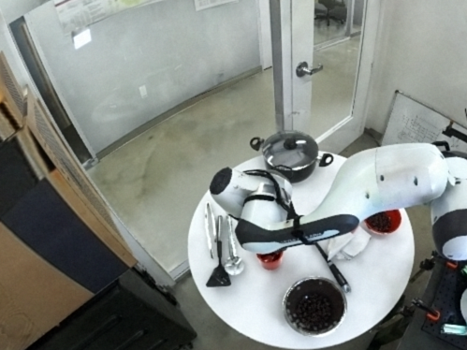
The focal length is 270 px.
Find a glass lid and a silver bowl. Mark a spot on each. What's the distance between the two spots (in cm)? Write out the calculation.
Glass lid: pixel (293, 150), depth ≈ 114.2 cm
Silver bowl: pixel (330, 291), depth ≈ 82.7 cm
Gap in the image plane ≈ 50.4 cm
Depth gap = 114.2 - 82.7 = 31.5 cm
Distance = √(gap in the image plane² + depth gap²) = √(50.4² + 31.5²) = 59.4 cm
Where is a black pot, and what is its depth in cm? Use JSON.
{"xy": [301, 175], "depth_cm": 114.0}
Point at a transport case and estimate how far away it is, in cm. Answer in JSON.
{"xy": [121, 321], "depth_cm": 78.0}
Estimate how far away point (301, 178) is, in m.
1.154
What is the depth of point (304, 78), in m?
1.430
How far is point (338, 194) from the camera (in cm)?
43.5
